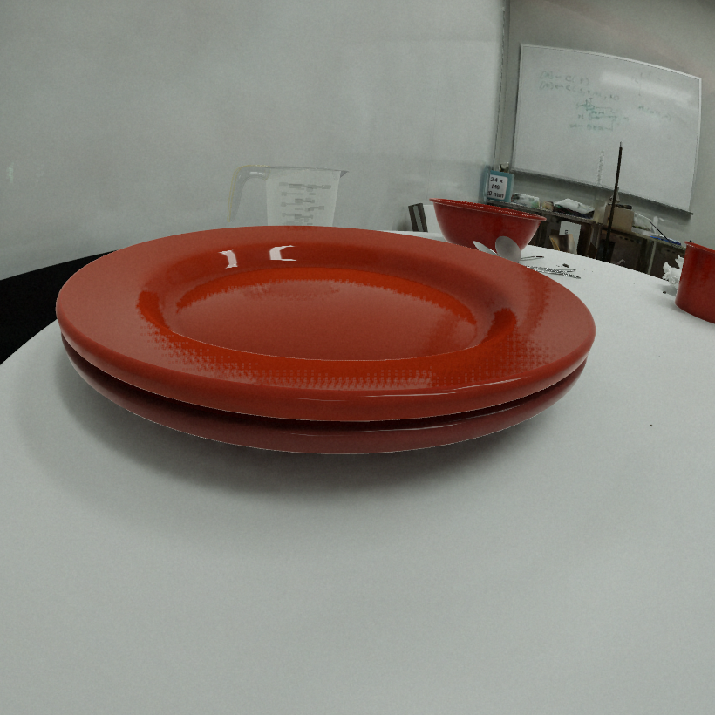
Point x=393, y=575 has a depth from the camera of 7.3 cm.
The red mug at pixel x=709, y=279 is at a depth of 28.5 cm.
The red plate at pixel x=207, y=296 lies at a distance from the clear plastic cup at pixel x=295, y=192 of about 20.0 cm.
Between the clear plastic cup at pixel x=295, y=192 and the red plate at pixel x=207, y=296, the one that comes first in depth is the red plate.
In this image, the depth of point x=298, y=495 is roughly 9.3 cm.
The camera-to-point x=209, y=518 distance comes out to 8.2 cm.
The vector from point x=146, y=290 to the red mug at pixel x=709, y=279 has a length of 51.2 cm.
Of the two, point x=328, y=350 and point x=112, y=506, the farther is point x=328, y=350.
